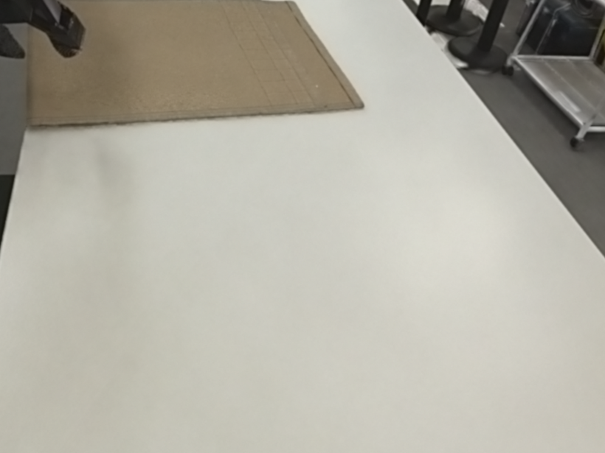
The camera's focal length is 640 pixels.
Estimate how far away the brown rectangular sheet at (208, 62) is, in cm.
86.5
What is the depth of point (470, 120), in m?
0.86
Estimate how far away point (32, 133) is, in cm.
71.5
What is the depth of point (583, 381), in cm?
54.6
